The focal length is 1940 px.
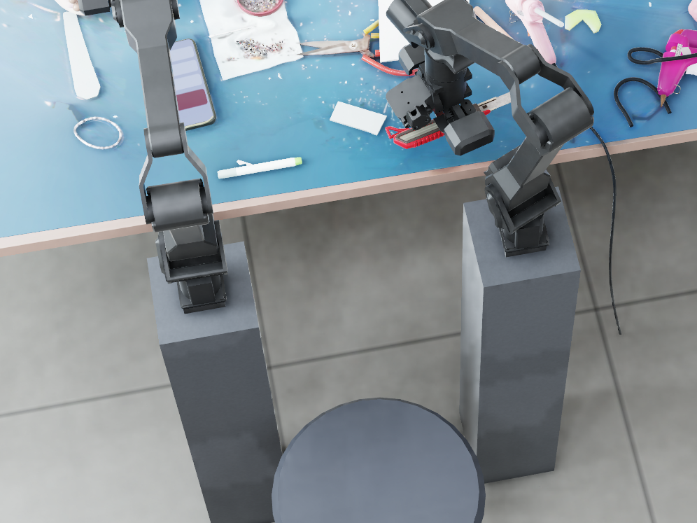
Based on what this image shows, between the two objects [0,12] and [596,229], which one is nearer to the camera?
[0,12]

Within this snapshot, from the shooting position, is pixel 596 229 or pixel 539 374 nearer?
pixel 539 374

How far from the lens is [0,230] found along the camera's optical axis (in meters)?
2.804

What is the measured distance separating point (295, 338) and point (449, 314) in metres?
0.283

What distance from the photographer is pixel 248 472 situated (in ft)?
10.340

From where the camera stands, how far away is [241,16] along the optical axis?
9.720 feet

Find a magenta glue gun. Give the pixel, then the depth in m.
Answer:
[672,75], 2.848 m

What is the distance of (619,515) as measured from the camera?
3.339 m

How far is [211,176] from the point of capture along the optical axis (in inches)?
111.52

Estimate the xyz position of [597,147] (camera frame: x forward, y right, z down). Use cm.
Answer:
(283.1, 36.3, -16.6)

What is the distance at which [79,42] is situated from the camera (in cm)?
295.4

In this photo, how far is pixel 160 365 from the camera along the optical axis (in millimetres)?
3513

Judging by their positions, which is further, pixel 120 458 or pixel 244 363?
pixel 120 458

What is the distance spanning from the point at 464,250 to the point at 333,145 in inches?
9.89

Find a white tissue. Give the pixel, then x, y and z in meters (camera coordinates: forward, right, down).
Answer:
(246,40), at (2.936, -0.154, -0.332)

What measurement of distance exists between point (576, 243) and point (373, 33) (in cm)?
83.8

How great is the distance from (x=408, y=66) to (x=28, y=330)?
3.713 ft

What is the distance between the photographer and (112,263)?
3.619m

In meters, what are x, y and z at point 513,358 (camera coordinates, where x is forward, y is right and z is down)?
(2.952, 0.251, 0.148)
